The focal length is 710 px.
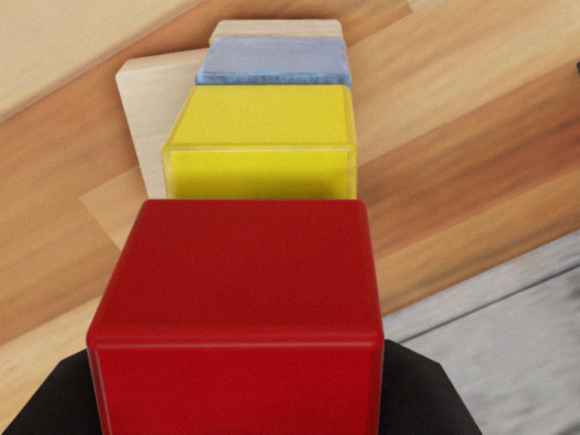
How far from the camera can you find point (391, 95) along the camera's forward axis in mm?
186

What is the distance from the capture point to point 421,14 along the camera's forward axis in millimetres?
176

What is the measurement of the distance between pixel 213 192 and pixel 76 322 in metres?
0.14

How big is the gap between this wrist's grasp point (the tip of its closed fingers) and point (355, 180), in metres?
0.04

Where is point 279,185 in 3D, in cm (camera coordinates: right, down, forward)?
(-0.2, -0.5, 10.5)

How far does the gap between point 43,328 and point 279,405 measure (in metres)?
0.17

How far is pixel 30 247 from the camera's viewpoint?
0.21 metres

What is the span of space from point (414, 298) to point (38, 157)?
117mm

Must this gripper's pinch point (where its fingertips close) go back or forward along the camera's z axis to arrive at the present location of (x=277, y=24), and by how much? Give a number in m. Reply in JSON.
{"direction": "forward", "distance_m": 0.060}

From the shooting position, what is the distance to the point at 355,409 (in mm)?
71

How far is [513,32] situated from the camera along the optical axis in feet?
0.58

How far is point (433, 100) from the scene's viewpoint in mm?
186

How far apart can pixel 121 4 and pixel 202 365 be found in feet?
0.43

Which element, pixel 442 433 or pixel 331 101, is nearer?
pixel 442 433

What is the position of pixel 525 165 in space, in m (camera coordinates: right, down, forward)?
(0.065, -0.014, 0.194)

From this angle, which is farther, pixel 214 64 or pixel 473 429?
pixel 214 64

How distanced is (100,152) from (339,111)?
10.1cm

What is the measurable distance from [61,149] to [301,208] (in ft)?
0.41

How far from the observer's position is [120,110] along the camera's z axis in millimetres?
189

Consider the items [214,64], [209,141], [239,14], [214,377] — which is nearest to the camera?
[214,377]

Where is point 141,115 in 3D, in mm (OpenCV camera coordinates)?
(-37, -25, 177)

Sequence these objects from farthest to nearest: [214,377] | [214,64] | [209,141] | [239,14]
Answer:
[239,14], [214,64], [209,141], [214,377]

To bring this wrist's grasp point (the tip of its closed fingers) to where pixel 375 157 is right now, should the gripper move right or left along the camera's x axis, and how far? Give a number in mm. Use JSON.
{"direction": "right", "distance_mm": 28}

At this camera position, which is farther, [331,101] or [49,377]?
[331,101]

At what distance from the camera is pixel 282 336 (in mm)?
68

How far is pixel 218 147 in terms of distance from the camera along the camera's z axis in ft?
0.34

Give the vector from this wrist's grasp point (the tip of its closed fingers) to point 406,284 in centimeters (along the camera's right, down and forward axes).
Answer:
(4.0, -0.6, 11.4)
